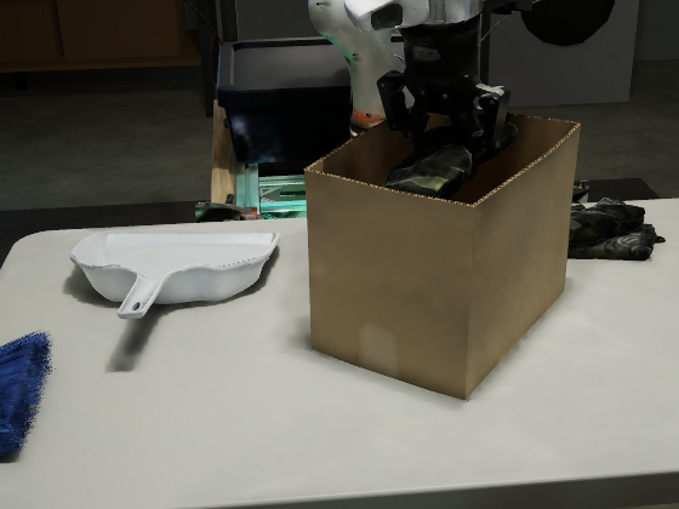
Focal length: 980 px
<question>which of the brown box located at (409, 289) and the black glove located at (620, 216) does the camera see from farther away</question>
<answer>black glove</answer>
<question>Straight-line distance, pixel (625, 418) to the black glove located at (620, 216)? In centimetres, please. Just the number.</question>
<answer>40.7</answer>
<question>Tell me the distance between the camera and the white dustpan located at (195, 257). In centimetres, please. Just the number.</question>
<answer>128.3</answer>
